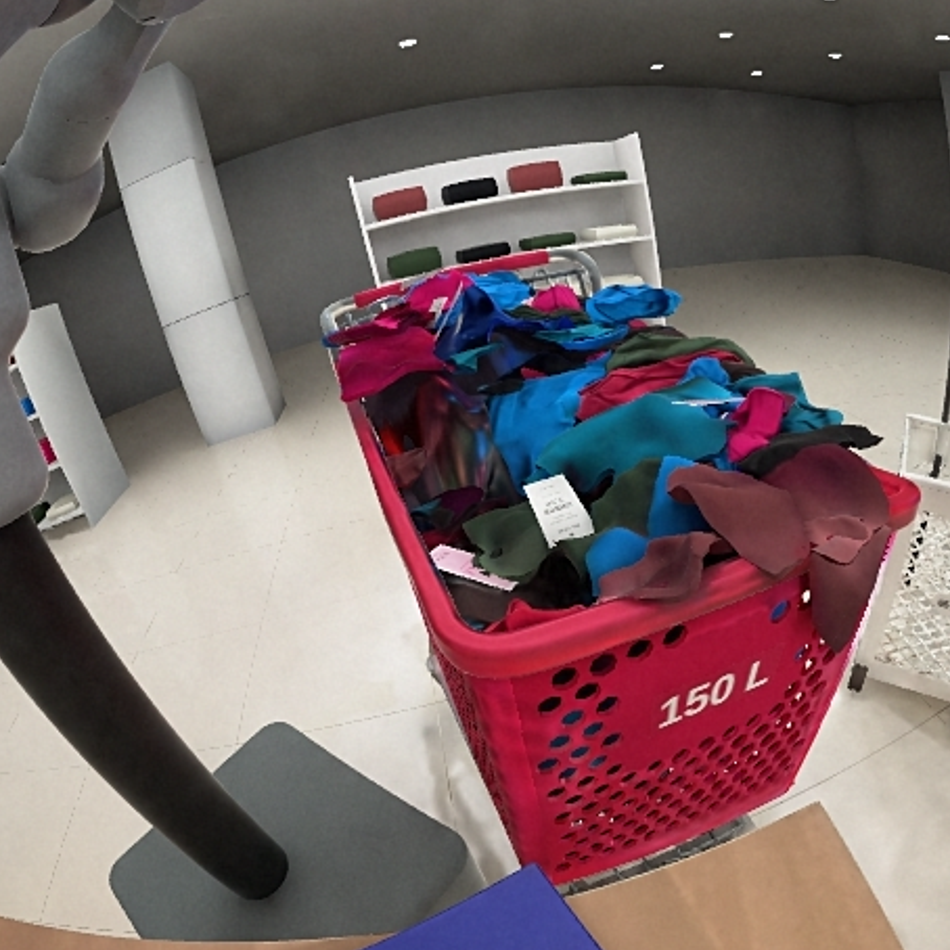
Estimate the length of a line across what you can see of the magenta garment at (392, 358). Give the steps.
Physical size: about 12.9 cm
Opposite edges: (339, 377), (434, 345)
Size in the image = sqrt((434 - 339)^2 + (377 - 345)^2) = 100 px
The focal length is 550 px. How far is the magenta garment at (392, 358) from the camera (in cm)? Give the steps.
Depth = focal length * physical size / size in the image = 550 * 12.9 / 100 = 71.0 cm
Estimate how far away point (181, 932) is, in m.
0.70
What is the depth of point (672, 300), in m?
0.77
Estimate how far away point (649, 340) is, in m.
0.64
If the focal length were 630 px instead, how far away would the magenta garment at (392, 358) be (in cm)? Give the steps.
Depth = focal length * physical size / size in the image = 630 * 12.9 / 100 = 81.3 cm
